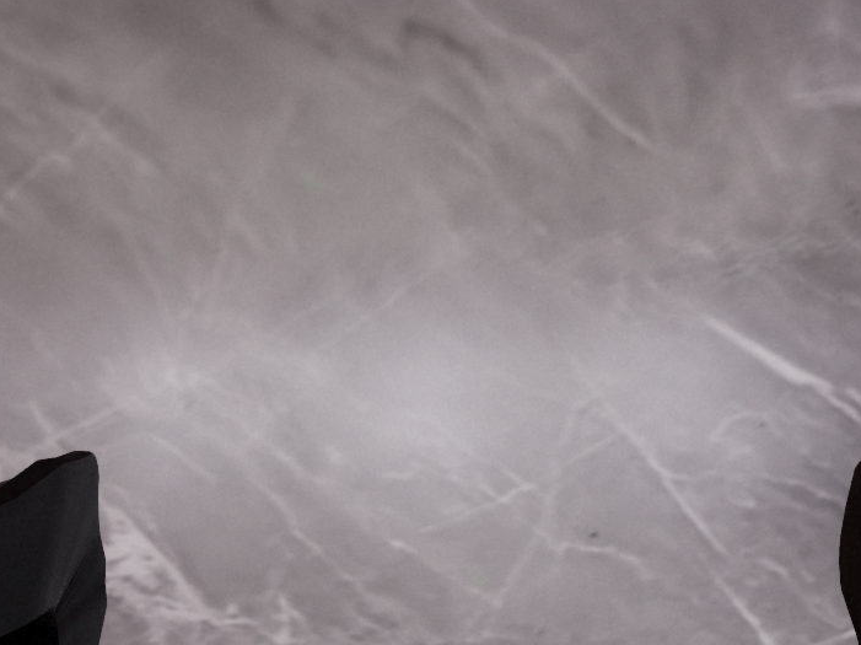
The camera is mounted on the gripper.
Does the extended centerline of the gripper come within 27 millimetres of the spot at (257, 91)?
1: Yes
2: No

2: No

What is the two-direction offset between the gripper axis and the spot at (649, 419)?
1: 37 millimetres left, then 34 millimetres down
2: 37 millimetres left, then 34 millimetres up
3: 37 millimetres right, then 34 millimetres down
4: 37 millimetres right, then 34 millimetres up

3: 37 millimetres right, then 34 millimetres down

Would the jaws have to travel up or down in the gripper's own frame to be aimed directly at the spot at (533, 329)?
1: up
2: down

2: down

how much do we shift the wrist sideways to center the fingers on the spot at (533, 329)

14 millimetres right.

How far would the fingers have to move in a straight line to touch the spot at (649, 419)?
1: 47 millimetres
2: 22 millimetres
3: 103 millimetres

3: 103 millimetres

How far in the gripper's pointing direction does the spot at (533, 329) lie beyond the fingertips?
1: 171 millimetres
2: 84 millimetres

2: 84 millimetres

